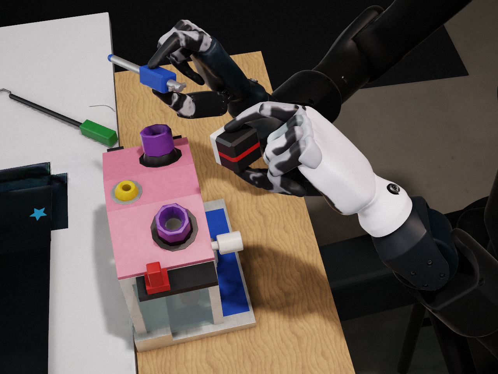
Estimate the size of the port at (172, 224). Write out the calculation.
True size ≈ 4.1 cm
Edge pixels: (169, 204), (176, 241)
Apparent size = √((176 − 169)² + (241 − 204)²) = 38 px
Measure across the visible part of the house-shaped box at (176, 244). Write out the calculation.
True size ≈ 22.6 cm
Edge pixels: (160, 156), (195, 339)
Apparent size = √((195 − 160)² + (339 − 156)²) = 186 px
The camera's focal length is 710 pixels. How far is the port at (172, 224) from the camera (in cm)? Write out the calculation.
Depth = focal length × true size ÷ apparent size = 710 × 4.1 ÷ 38 = 76.6 cm
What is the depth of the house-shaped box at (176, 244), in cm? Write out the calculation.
Depth = focal length × true size ÷ apparent size = 710 × 22.6 ÷ 186 = 86.3 cm
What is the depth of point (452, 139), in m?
2.066
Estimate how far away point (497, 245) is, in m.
0.924
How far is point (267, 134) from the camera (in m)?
0.880
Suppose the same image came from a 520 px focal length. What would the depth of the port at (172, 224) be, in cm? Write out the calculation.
Depth = focal length × true size ÷ apparent size = 520 × 4.1 ÷ 38 = 56.1 cm
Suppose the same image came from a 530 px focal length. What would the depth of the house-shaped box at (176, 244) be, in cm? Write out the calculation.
Depth = focal length × true size ÷ apparent size = 530 × 22.6 ÷ 186 = 64.4 cm
